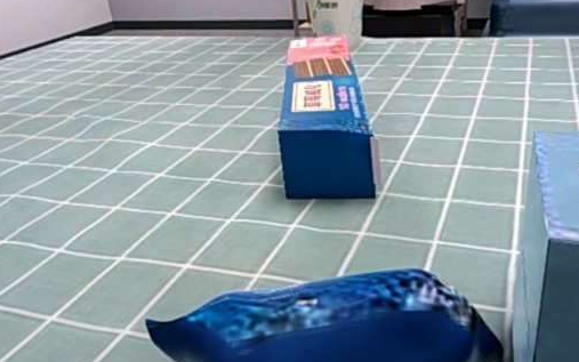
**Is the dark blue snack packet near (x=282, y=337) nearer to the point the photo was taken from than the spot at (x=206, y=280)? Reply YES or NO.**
YES

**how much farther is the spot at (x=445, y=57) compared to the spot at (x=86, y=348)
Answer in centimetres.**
35.6 centimeters farther.

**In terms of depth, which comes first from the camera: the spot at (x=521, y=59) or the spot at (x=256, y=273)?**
Should be the spot at (x=256, y=273).

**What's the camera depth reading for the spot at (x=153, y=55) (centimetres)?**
Depth: 73.0 centimeters.

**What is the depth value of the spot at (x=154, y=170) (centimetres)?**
That's 39.6 centimeters.

